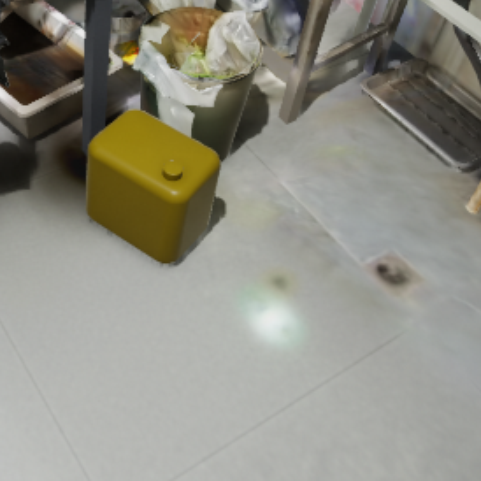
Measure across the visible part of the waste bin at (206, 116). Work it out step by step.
Actual span ≈ 28.4 cm
Opposite edges: (138, 52), (249, 91)
Span in the image = √((249 − 138)² + (91 − 52)²) = 118 px
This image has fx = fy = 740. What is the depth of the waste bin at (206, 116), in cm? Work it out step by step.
Depth = focal length × actual span ÷ span in the image = 740 × 28.4 ÷ 118 = 178.1 cm
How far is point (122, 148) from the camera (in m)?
1.615
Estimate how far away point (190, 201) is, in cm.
156.9
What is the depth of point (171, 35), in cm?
192.4
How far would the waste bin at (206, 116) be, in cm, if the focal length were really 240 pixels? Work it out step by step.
Depth = focal length × actual span ÷ span in the image = 240 × 28.4 ÷ 118 = 57.8 cm
